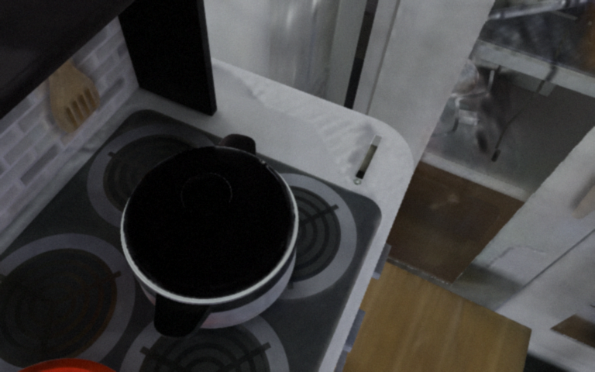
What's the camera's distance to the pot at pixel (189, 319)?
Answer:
Depth: 29 cm.
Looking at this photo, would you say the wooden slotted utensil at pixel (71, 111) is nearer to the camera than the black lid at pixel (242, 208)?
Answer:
No
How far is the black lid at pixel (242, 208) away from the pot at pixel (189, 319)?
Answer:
Somewhere around 8 cm.
